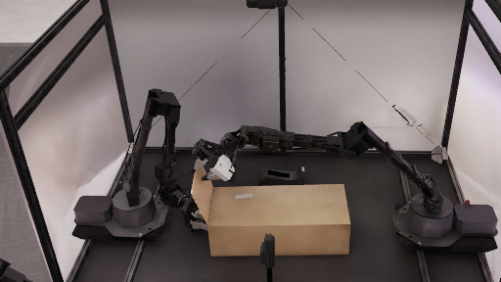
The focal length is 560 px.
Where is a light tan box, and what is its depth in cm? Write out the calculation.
Location: (324, 221)
Edge pixels: (199, 211), (348, 211)
Size in pixels = 348 - 199 = 149 px
Actual size: about 43.9 cm
Depth = focal length * actual size / size in pixels = 560 * 43.9 / 149 = 165.0 cm
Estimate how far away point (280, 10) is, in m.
1.829
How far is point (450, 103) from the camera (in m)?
1.958
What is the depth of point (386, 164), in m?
2.072
